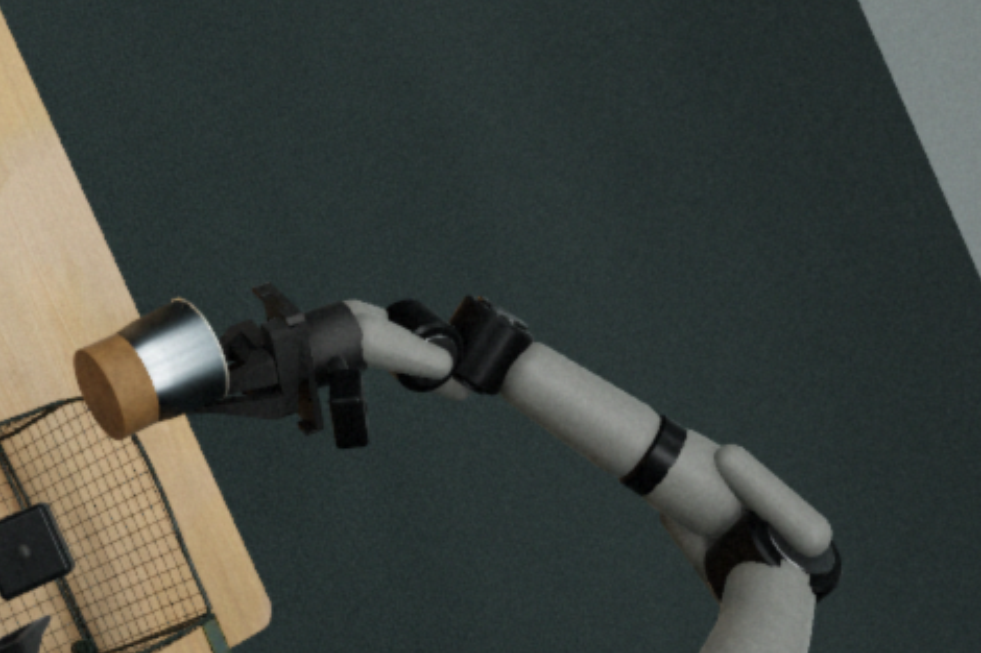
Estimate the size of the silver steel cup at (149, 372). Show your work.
Actual size ≈ 10.5 cm
Edge pixels: (87, 404), (216, 340)
Size in pixels = √((216 − 87)² + (404 − 340)²) = 144 px
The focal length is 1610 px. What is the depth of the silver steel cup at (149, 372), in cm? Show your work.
Distance from the camera = focal length × actual size / size in pixels = 1610 × 10.5 / 144 = 117.4 cm
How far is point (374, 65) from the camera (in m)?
2.808
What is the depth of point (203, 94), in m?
2.494
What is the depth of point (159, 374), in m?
1.095
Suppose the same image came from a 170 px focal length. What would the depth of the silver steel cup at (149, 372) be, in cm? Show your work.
Distance from the camera = focal length × actual size / size in pixels = 170 × 10.5 / 144 = 12.4 cm
